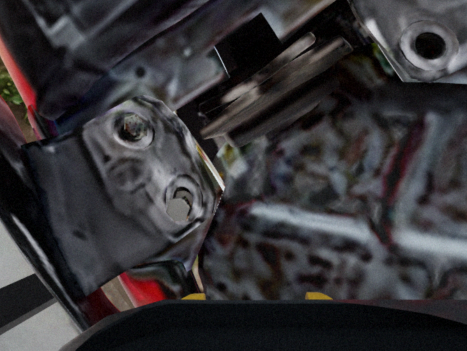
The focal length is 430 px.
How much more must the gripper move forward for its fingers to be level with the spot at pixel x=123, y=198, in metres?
0.066 metres ahead.
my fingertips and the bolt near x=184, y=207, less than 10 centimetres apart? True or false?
true
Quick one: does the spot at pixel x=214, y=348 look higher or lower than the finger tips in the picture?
The spot at pixel x=214, y=348 is lower in the picture.
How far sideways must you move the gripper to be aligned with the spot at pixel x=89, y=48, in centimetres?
Maybe 6.5 centimetres to the left.
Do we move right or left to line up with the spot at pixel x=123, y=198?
Left!
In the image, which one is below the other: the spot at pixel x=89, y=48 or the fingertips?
The fingertips appear below the spot at pixel x=89, y=48 in the image.
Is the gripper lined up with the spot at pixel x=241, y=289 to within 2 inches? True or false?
false
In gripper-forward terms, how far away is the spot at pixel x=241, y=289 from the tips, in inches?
Approximately 2.4 inches.
